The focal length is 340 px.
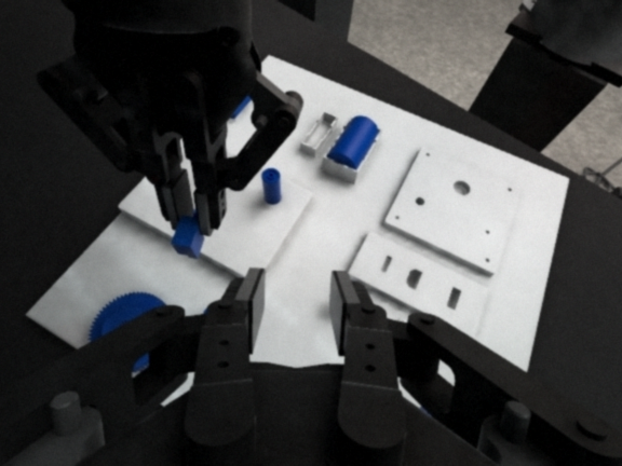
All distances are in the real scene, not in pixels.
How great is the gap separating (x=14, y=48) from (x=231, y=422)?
584mm

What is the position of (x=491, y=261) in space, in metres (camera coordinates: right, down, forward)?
(0.167, 0.027, 0.317)

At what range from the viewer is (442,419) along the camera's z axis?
10.0 centimetres

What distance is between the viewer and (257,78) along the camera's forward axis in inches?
6.30

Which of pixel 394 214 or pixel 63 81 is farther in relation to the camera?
pixel 394 214

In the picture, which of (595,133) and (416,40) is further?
(416,40)

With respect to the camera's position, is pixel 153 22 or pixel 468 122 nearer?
pixel 153 22

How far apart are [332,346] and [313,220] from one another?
0.119 metres

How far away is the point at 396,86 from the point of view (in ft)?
1.437

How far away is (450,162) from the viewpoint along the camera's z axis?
368mm

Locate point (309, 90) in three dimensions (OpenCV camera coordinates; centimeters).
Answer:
(-0.2, -17.4, 41.6)

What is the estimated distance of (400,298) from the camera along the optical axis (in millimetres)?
296

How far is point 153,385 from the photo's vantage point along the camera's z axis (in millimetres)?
104

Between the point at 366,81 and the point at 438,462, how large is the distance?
44.7 cm

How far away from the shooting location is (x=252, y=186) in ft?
1.092

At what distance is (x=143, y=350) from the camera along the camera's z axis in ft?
0.307

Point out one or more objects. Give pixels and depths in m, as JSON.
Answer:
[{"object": "thick blue cylinder", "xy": [349, 140], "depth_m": 0.340}, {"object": "blue rectangular peg", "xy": [190, 235], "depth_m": 0.215}]
